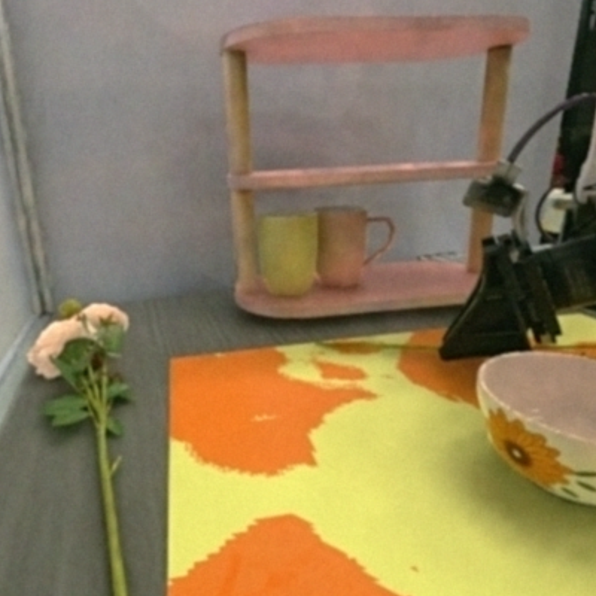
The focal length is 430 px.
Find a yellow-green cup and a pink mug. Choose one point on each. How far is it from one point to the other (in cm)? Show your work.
Yellow-green cup: pixel (279, 260), depth ~ 57.2 cm
Pink mug: pixel (334, 262), depth ~ 60.6 cm
Gap across the image ~ 8.0 cm
Depth gap = 60.6 - 57.2 = 3.4 cm
Total distance = sqrt(gap across the image**2 + depth gap**2) = sqrt(8.0**2 + 3.4**2) = 8.7 cm
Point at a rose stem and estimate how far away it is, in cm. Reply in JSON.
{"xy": [67, 344], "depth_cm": 45.5}
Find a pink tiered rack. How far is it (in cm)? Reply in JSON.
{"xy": [312, 39], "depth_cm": 50.0}
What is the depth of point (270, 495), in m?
0.285
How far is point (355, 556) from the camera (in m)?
0.239
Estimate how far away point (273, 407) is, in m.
0.385
